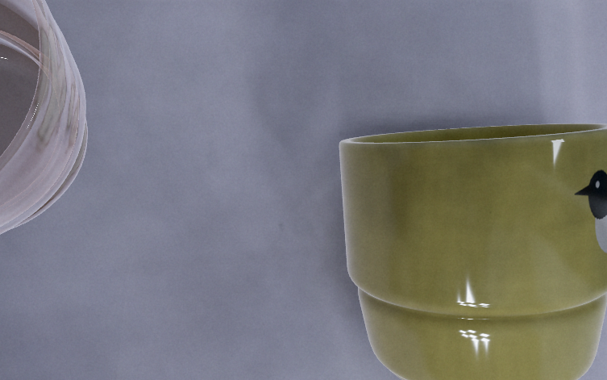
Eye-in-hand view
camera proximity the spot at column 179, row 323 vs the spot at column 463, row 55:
the spot at column 179, row 323
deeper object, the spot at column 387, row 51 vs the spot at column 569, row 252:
the spot at column 387, row 51
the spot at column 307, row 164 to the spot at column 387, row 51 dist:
60 millimetres
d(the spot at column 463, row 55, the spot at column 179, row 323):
160 millimetres
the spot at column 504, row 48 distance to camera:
245 millimetres
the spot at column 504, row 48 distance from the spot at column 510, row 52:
3 millimetres
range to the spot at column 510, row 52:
246 millimetres
